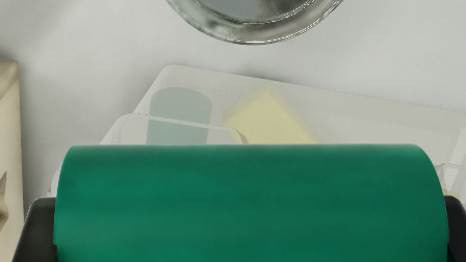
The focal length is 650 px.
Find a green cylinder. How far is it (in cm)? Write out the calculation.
Location: (126, 213)
Edge pixels: (54, 232), (449, 230)
Size in pixels = √((449 - 54)² + (232 - 230)²) = 395 px
Physical size ≈ 5.9 cm
Depth = focal length × physical size / size in pixels = 650 × 5.9 / 395 = 9.7 cm
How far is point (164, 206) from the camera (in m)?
0.098
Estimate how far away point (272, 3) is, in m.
0.172
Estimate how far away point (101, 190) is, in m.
0.100
